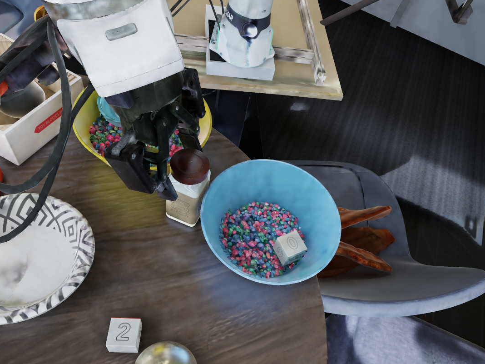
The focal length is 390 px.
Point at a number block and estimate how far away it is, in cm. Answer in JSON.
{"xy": [123, 333], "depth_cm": 40.6}
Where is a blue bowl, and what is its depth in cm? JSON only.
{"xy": [285, 178], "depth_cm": 54.2}
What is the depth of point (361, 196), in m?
1.474
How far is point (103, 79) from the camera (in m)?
0.259
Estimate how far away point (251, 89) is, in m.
1.127
